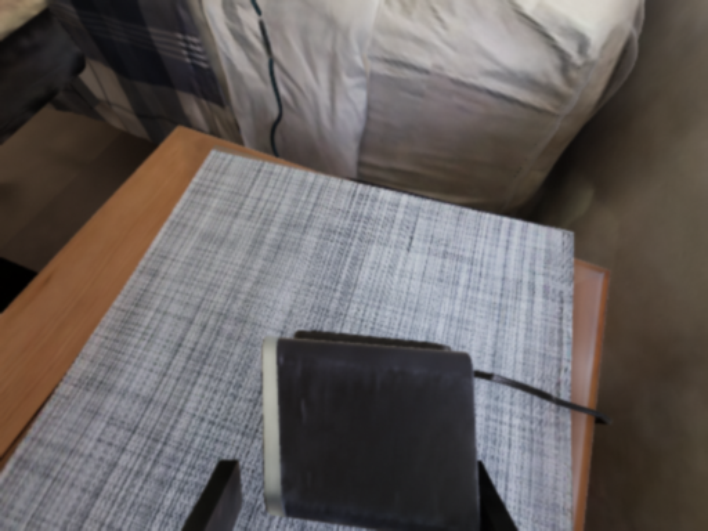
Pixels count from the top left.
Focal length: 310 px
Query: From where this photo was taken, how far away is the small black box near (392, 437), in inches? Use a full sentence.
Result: The range from the camera to the small black box near (392, 437) is 4.2 in.
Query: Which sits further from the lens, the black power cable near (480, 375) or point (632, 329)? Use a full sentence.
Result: Between the black power cable near (480, 375) and point (632, 329), the one that lies farther from the camera is point (632, 329).
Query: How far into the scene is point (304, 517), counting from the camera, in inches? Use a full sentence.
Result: Seen from the camera, point (304, 517) lies at a depth of 4.0 in.
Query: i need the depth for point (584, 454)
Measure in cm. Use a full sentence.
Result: The estimated depth of point (584, 454) from the camera is 18.9 cm.
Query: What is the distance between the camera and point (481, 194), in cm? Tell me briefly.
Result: The depth of point (481, 194) is 51.8 cm.
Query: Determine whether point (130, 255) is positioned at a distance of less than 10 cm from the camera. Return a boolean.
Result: false
